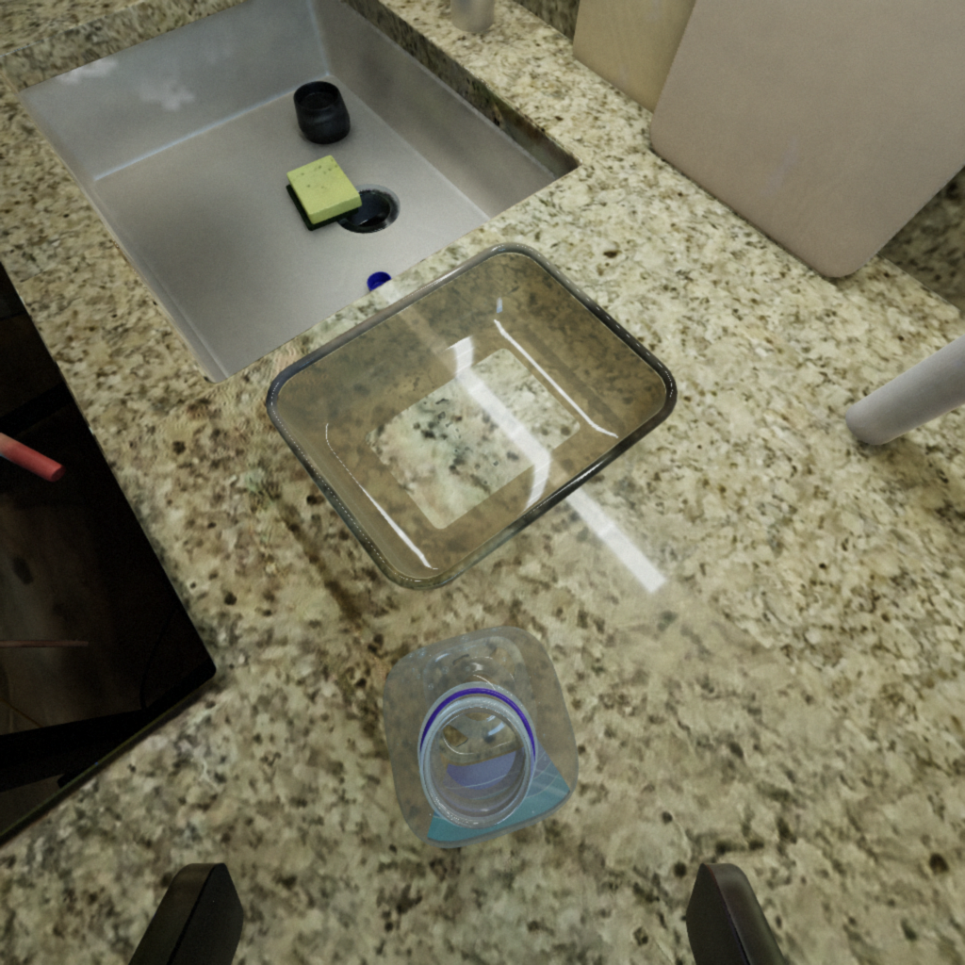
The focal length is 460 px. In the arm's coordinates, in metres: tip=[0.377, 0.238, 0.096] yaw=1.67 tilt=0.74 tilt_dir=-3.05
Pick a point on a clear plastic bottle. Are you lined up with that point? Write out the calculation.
Clear plastic bottle: pixel (521, 775)
Where the gripper would land if lowered straight down: (475, 712)
Gap right in the picture ≈ 0.014 m
Gap up in the picture ≈ 0.005 m, after correcting for the viewing angle (in raw pixels, the point is below the landing spot)
Picture right, in the arm's axes = (cos(yaw), sin(yaw)) = (cos(1.67), sin(1.67)) = (-0.099, 0.995)
Picture up, in the arm's axes = (-sin(yaw), cos(yaw)) = (-0.995, -0.099)
Move = gap right × picture right + gap up × picture up = 0.014 × (-0.099, 0.995) + 0.005 × (-0.995, -0.099) = (-0.006, 0.013) m
Goal = tip + move = (0.377, 0.238) + (-0.006, 0.013) = (0.371, 0.251) m
Length of the move = √((-0.006)² + 0.013²) = 0.014 m
Lined up (within 0.02 m)? 0.014 < 0.02, so yes
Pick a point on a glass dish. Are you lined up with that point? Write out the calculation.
Glass dish: pixel (477, 318)
Where the gripper would land if lowered straight down: (475, 712)
Gap right in the picture ≈ 0.000 m
Gap up in the picture ≈ 0.276 m
Picture right, in the arm's axes = (cos(yaw), sin(yaw)) = (cos(1.67), sin(1.67)) = (-0.099, 0.995)
Picture up, in the arm's axes = (-sin(yaw), cos(yaw)) = (-0.995, -0.099)
Move = gap right × picture right + gap up × picture up = 0.000 × (-0.099, 0.995) + 0.276 × (-0.995, -0.099) = (-0.275, -0.027) m
Goal = tip + move = (0.377, 0.238) + (-0.275, -0.027) = (0.102, 0.211) m
Length of the move = √((-0.275)² + (-0.027)²) = 0.276 m
Lined up (within 0.02 m)? 0.276 ≥ 0.02, so no
